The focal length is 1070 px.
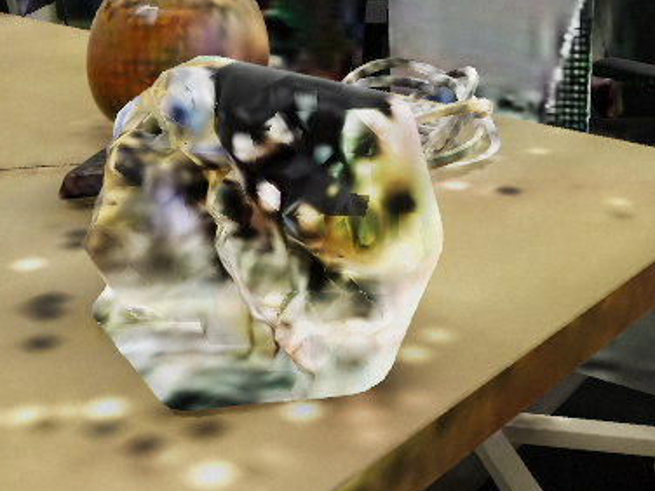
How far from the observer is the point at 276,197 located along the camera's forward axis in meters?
0.342

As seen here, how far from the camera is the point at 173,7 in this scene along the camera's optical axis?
618 millimetres

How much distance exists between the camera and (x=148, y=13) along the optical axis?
0.618 metres

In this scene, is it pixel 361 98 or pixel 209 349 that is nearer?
pixel 361 98

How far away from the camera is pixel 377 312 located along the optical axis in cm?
33.7

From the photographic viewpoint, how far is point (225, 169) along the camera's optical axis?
0.359 m

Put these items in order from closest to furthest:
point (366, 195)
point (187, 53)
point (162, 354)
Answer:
point (366, 195)
point (162, 354)
point (187, 53)

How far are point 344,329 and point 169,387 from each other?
0.065 meters

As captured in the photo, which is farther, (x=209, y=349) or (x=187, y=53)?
(x=187, y=53)

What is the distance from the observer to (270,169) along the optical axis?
336 mm

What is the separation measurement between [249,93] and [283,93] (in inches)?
0.49

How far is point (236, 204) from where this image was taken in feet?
1.142

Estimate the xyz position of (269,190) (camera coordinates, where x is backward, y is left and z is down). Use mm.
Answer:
(-341, 18, -17)

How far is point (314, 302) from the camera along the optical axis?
0.342 metres

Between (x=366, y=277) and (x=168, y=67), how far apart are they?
316 millimetres

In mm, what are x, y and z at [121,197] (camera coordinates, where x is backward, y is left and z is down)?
(-368, 70, -16)

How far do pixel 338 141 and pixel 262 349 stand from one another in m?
0.096
